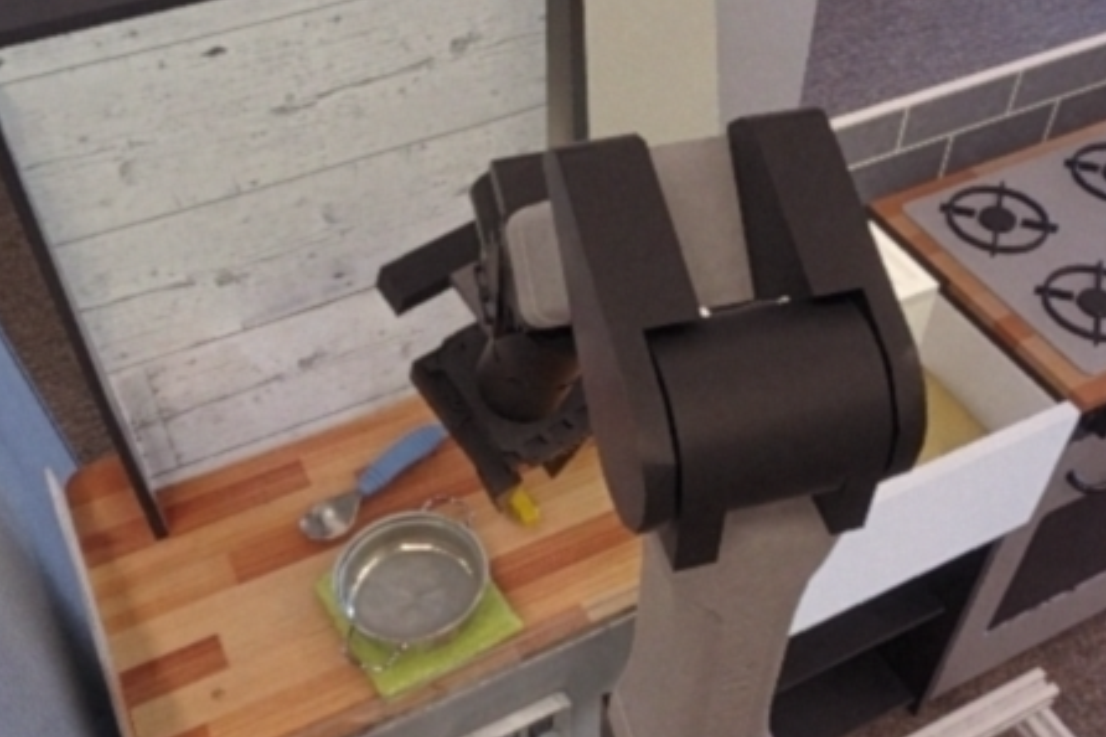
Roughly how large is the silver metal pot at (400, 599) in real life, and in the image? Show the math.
True size ≈ 9.9 cm
Opposite edges: (337, 607), (485, 556)
Size in pixels = sqrt((485 - 337)^2 + (607 - 556)^2) = 157 px
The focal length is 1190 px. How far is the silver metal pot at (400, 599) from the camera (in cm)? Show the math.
Depth = focal length * true size / size in pixels = 1190 * 9.9 / 157 = 75.0 cm
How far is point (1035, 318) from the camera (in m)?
0.977
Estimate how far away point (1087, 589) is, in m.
1.299
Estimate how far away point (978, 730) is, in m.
0.734
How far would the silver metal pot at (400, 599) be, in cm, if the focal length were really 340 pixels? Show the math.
Depth = focal length * true size / size in pixels = 340 * 9.9 / 157 = 21.4 cm
